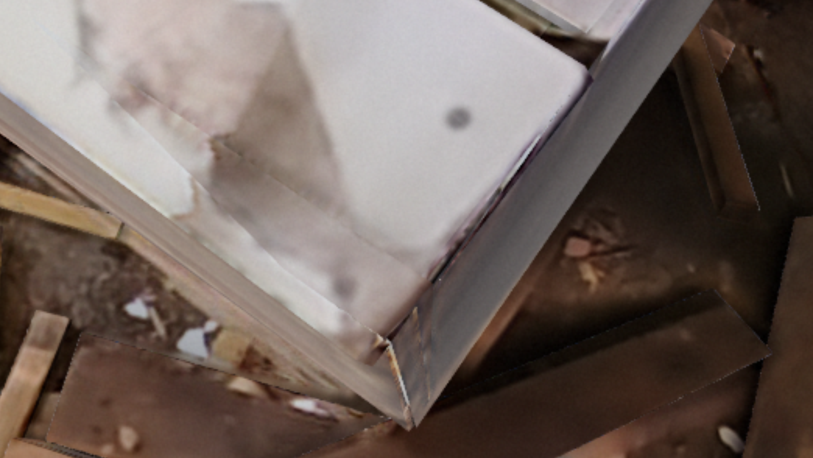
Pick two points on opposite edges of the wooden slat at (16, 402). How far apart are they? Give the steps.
Actual size ≈ 2.4 cm
Edges: (0, 395), (35, 410)
Apparent size = √((35 − 0)² + (410 − 395)²) = 38 px
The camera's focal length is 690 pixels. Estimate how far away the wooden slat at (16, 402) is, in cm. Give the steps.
Depth = focal length × actual size / apparent size = 690 × 2.4 / 38 = 43.6 cm
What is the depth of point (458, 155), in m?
0.15
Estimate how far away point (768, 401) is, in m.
0.47
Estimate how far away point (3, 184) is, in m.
0.46
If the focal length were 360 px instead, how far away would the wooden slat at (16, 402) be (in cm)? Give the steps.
Depth = focal length × actual size / apparent size = 360 × 2.4 / 38 = 22.7 cm
